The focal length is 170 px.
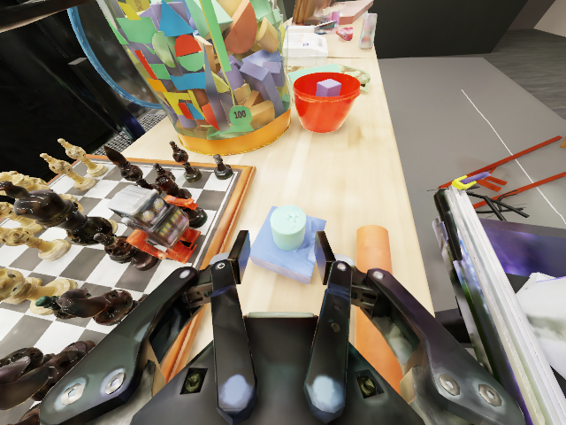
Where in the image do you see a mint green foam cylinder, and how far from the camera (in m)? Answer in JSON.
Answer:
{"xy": [291, 224], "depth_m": 0.168}

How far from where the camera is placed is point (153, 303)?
76 millimetres

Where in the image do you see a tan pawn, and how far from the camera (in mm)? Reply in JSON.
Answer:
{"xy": [67, 168], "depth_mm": 262}

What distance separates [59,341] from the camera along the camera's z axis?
0.168 metres

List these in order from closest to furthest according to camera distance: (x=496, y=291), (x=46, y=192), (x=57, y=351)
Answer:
(x=46, y=192), (x=57, y=351), (x=496, y=291)

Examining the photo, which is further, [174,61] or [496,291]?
[496,291]

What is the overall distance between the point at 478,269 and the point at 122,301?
515 millimetres

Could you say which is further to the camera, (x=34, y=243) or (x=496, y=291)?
(x=496, y=291)

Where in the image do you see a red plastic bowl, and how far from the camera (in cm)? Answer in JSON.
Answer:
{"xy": [327, 110], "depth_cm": 33.3}

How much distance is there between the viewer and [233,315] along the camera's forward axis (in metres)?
0.067

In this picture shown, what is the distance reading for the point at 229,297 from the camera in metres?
0.074

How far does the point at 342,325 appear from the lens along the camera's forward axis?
0.212ft

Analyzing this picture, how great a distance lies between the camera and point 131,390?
2.12 inches

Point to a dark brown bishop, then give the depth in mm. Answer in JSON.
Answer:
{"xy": [135, 171], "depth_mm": 239}

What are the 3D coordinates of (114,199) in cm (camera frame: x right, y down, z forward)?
(-14.2, -1.1, 14.4)

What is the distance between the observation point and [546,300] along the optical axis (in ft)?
0.807

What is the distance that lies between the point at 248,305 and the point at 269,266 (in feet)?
0.166

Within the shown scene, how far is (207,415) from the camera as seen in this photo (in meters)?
0.048

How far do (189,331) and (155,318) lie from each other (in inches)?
5.22

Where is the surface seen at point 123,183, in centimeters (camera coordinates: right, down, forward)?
(-27.8, -5.0, 29.6)

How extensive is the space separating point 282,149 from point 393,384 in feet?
1.196
